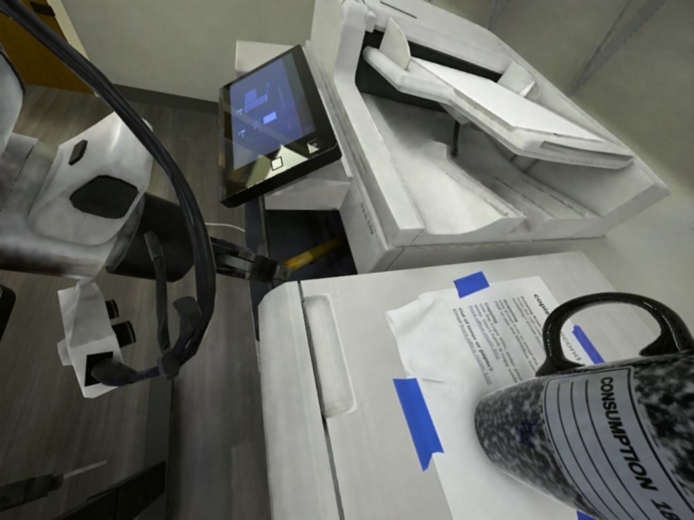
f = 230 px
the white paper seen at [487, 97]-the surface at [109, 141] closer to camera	the surface at [109, 141]
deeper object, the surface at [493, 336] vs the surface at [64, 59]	the surface at [493, 336]
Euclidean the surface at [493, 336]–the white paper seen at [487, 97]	33.2cm
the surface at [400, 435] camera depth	19.0cm
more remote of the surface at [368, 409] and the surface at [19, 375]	the surface at [19, 375]
